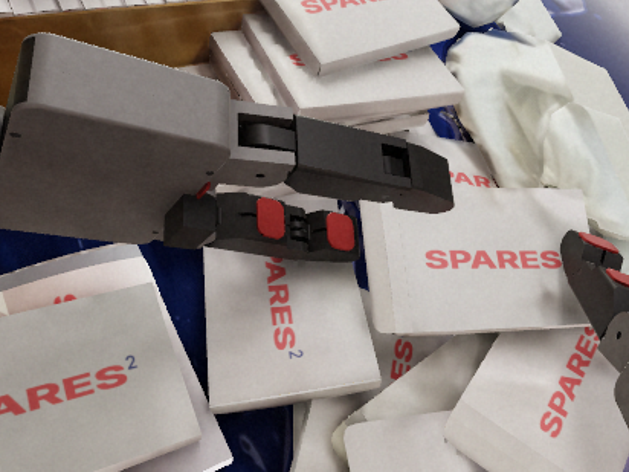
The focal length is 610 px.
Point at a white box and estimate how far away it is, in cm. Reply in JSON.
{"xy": [243, 74], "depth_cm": 58.1}
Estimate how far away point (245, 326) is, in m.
0.52
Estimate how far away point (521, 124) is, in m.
0.73
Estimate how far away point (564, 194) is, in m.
0.60
